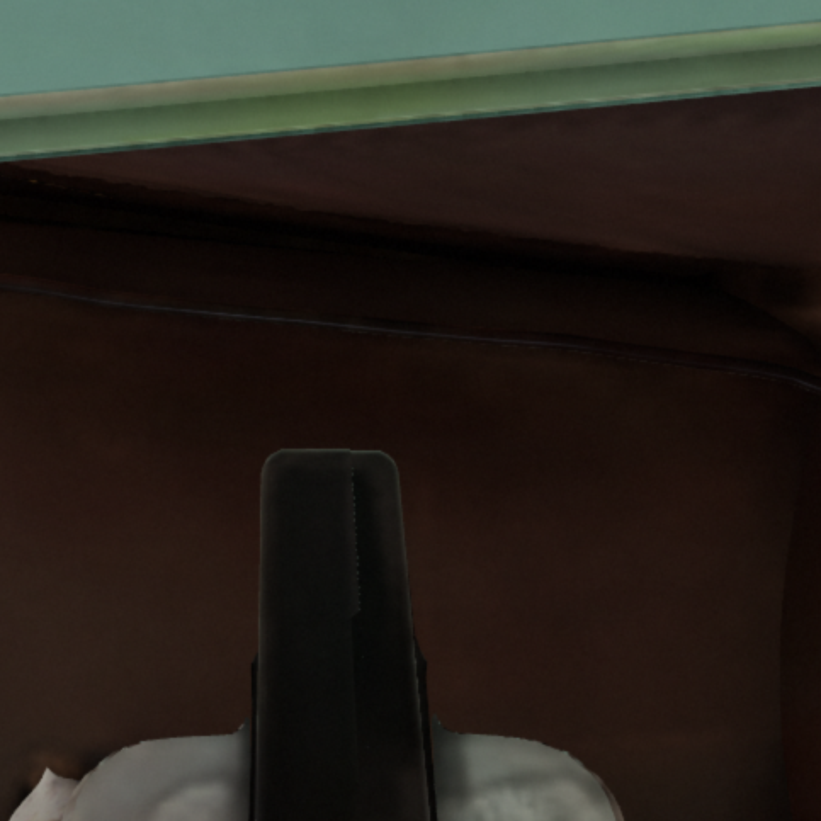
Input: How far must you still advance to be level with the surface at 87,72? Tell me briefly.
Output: The approach-axis offset between the TCP and the surface at 87,72 is 0.038 meters.
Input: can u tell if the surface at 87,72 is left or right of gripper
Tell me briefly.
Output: With the gripper as reference, the surface at 87,72 sits to the left.
